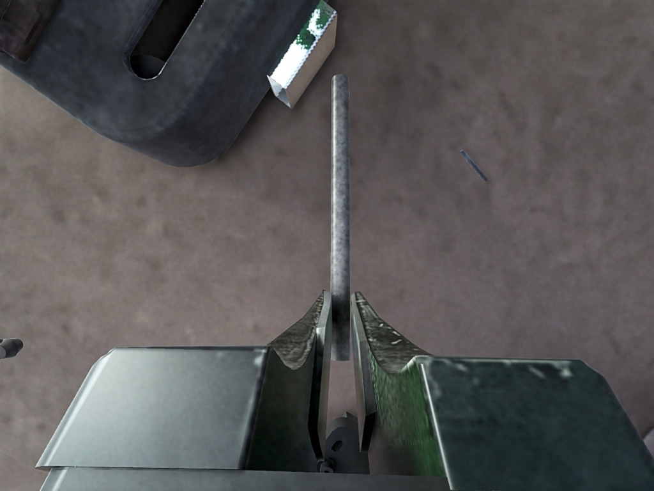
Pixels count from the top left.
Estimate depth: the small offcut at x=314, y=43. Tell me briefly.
Looks like 0.17 m.
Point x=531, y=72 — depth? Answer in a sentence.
It's roughly 0.21 m from the lens.
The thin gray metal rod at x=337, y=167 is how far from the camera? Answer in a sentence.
The thin gray metal rod at x=337, y=167 sits about 0.16 m away.
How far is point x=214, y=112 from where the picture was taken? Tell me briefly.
Maybe 0.16 m.
